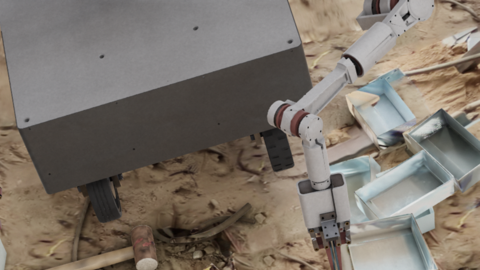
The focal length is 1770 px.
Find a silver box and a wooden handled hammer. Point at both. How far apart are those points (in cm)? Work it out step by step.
Silver box: pixel (408, 191), depth ≈ 348.7 cm
Wooden handled hammer: pixel (144, 254), depth ≈ 354.0 cm
Offset in the image plane ≈ 53.6 cm
Depth offset = 354.0 - 348.7 = 5.3 cm
Total distance = sqrt(offset in the image plane^2 + depth offset^2) = sqrt(53.6^2 + 5.3^2) = 53.9 cm
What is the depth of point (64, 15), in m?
3.50
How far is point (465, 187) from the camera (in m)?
3.46
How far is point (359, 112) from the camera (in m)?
3.71
